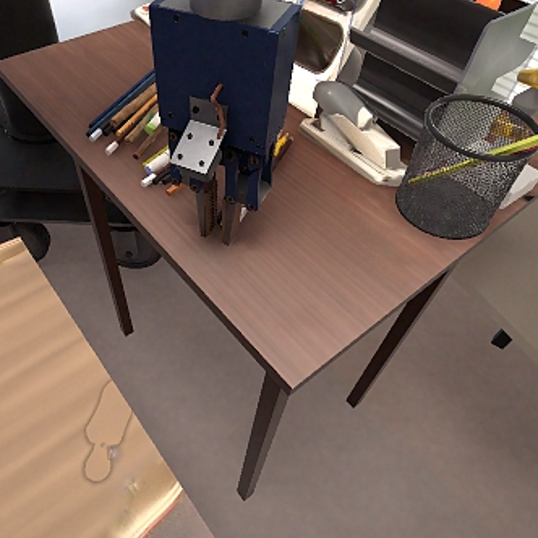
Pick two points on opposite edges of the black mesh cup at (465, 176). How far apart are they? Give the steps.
Physical span ≈ 12.5 cm
Edges: (443, 238), (494, 99)
Apparent span = √((494 − 443)² + (238 − 99)²) = 148 px
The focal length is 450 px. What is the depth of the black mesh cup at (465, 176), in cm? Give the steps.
Distance = focal length × physical span / apparent span = 450 × 12.5 / 148 = 38.0 cm
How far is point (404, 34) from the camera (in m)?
0.450
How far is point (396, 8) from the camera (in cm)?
44.5
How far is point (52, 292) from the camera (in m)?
0.703
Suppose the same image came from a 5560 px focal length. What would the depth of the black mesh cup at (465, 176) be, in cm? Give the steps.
Distance = focal length × physical span / apparent span = 5560 × 12.5 / 148 = 469.6 cm
